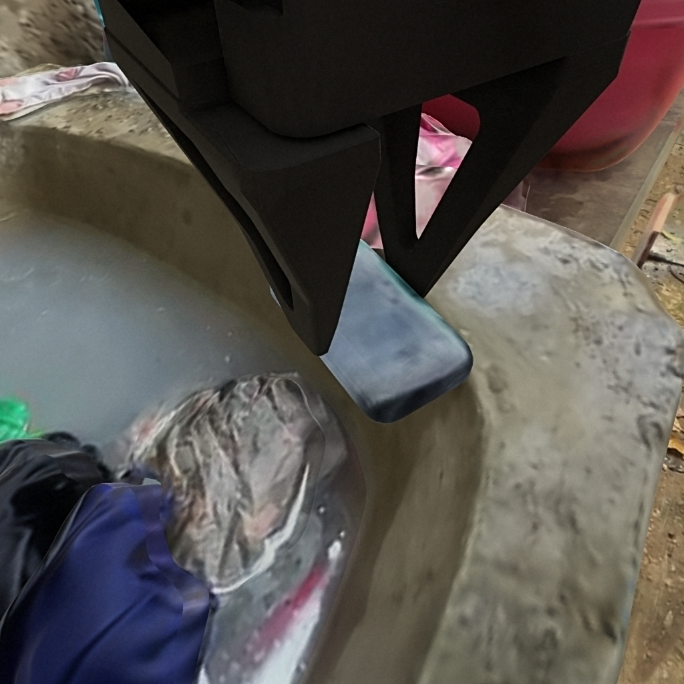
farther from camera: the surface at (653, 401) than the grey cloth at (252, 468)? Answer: No.
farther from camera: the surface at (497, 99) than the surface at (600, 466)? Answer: No.
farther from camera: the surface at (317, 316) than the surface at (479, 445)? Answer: No.
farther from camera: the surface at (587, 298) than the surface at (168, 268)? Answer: No.
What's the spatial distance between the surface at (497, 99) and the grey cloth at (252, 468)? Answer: 202 mm.
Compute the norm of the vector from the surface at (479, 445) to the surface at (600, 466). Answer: 42 mm.
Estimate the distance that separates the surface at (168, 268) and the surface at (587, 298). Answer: 266 mm.
